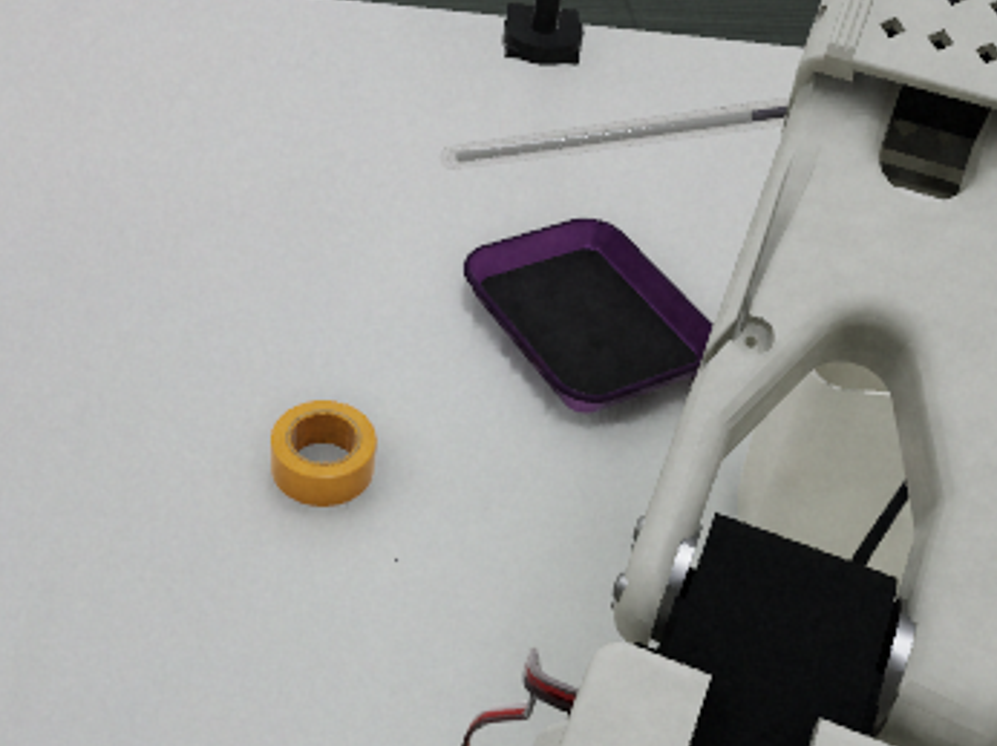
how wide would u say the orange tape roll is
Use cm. ~4.0 centimetres.
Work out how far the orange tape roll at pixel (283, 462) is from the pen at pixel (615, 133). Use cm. ~18.2 centimetres.
